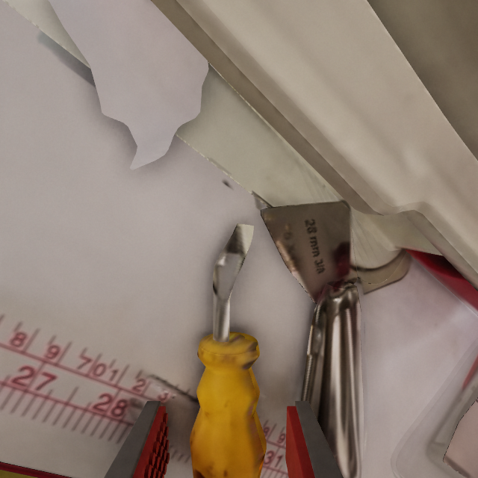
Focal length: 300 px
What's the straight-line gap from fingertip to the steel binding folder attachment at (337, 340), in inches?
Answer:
2.1in
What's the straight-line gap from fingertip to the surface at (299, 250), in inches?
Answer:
2.8in
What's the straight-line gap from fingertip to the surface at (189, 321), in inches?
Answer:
1.6in
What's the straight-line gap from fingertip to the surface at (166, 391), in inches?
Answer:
1.0in
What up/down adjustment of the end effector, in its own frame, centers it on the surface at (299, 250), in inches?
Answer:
2.4in up
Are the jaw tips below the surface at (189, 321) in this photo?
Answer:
yes
